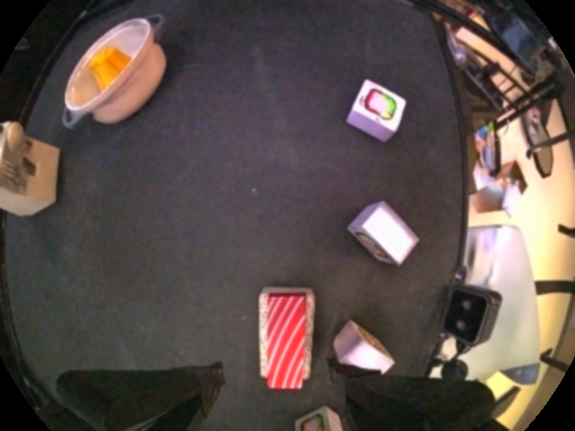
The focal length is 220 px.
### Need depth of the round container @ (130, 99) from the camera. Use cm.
Around 15.1 centimetres.

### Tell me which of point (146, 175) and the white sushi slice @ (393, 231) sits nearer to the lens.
The white sushi slice @ (393, 231) is nearer.

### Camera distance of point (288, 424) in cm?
It's 15.2 centimetres away.

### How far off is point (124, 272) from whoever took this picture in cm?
Roughly 16.5 centimetres.

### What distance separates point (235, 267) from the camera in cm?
Roughly 16.5 centimetres.

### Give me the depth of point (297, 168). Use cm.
Roughly 17.0 centimetres.

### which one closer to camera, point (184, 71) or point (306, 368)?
Pretty sure it's point (306, 368).

